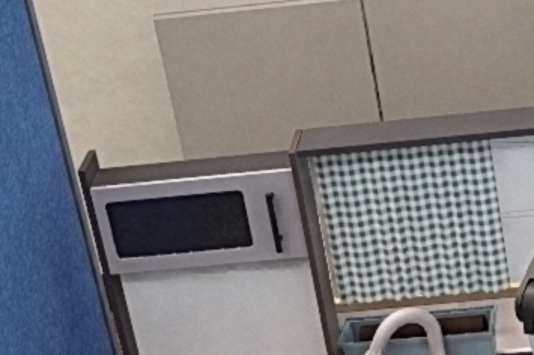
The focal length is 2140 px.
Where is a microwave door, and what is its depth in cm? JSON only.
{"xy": [173, 227], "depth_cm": 337.1}
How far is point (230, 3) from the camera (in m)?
4.369
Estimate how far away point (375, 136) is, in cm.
329.8
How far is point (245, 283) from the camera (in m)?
3.467
